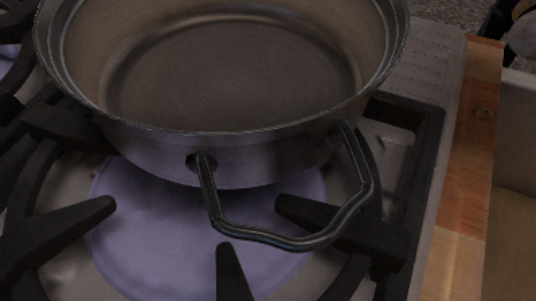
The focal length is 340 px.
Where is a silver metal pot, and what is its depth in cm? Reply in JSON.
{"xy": [255, 78], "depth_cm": 12.2}
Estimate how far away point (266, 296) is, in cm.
10.1
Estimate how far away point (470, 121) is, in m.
0.15
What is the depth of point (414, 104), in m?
0.13
